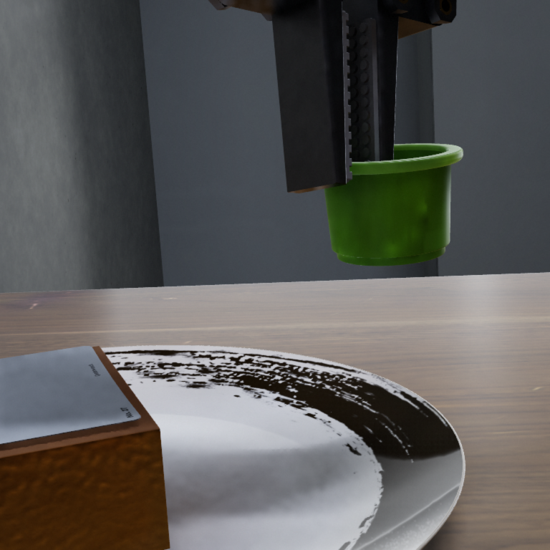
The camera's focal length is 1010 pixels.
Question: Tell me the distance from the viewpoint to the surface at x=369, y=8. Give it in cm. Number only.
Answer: 32.4

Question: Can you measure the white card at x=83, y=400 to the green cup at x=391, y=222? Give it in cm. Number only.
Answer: 11.0

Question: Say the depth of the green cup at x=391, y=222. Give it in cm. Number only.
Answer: 31.9

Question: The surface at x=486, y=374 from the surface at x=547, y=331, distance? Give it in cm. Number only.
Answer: 7.5

